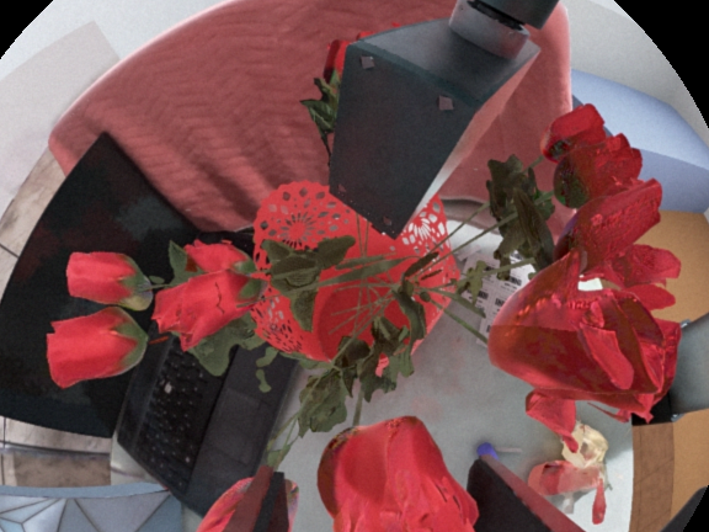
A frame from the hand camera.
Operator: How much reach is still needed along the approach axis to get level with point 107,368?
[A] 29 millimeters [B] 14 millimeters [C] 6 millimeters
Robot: A
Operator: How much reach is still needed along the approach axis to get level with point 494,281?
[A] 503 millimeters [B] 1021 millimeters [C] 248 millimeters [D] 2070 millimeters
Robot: C
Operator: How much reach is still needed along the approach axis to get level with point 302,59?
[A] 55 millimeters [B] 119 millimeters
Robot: B
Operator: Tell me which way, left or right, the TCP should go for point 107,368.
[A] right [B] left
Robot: B
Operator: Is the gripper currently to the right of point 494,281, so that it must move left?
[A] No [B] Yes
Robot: A
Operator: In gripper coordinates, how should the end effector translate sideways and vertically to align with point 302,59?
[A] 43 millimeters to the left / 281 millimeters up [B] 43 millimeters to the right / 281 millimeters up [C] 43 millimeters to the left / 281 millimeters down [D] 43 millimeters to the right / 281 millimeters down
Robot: A
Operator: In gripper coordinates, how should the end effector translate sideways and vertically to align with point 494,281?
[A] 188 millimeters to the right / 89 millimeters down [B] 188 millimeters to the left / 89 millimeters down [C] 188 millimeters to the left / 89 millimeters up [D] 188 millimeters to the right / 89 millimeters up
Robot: D
